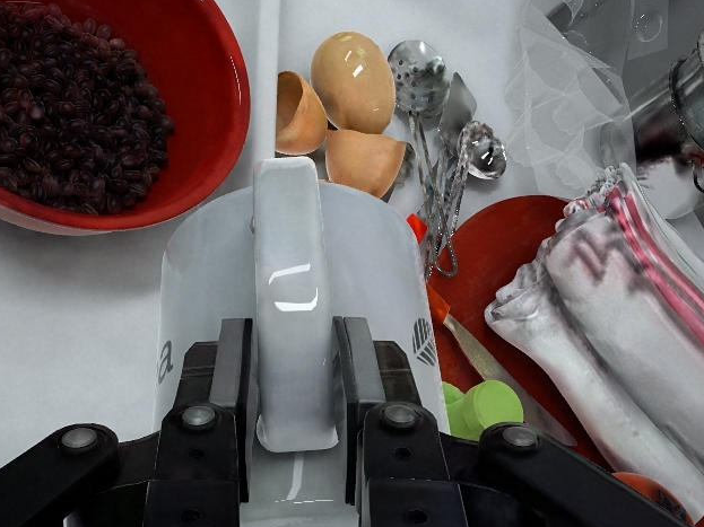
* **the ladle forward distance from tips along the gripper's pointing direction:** 353 mm
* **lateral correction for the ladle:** Right
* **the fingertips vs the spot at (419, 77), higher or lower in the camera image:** Lower
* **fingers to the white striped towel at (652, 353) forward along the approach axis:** 219 mm
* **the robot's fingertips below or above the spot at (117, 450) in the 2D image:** Above
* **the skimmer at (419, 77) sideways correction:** Right by 86 mm
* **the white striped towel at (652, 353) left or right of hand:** Right
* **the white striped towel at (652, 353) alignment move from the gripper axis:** Right by 188 mm, then down by 118 mm
